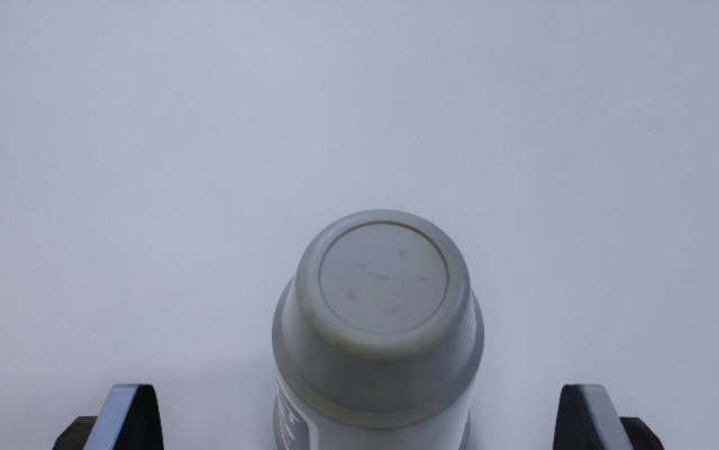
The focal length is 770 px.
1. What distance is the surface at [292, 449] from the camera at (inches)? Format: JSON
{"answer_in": 6.5}
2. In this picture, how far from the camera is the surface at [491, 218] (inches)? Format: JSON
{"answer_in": 8.4}
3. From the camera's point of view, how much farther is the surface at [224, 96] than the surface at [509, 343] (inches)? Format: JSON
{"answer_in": 1.6}
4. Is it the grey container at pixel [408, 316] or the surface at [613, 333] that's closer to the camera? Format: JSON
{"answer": "grey container at pixel [408, 316]"}
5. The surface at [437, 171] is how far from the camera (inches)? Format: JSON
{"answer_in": 8.7}
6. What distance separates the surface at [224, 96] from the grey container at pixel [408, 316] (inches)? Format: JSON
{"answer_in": 5.4}
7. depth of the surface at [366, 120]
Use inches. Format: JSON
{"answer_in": 9.1}
